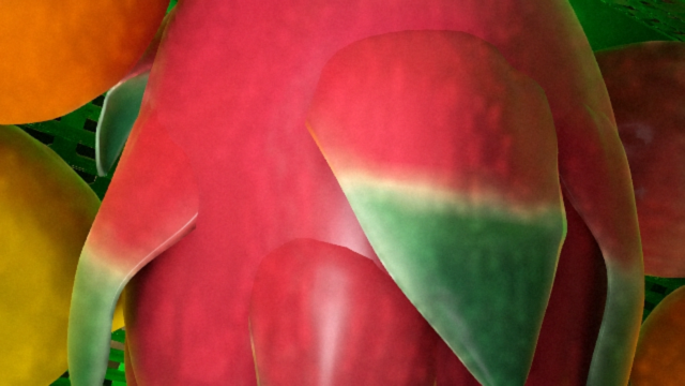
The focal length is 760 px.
Input: What distance separates the spot at pixel x=484, y=193 from the spot at pixel x=346, y=182? Give it in cm. Just the number.
Output: 1.6
Input: How far is the spot at pixel x=46, y=122 from me, looking through this camera? Give it in cm. Just the number.
Output: 17.6
Input: what depth is the spot at pixel x=484, y=193 at
Give it in cm. Just the number.
Output: 9.1
